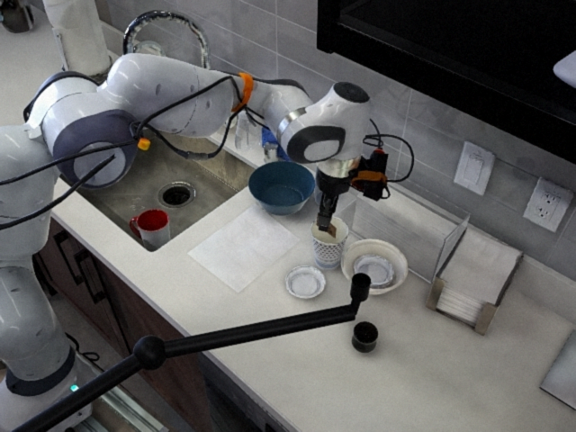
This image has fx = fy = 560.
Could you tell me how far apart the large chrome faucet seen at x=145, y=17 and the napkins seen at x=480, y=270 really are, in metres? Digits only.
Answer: 1.04
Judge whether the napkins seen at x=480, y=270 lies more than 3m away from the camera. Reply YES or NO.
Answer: NO
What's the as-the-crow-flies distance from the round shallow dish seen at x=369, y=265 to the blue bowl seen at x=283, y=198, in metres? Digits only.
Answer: 0.32
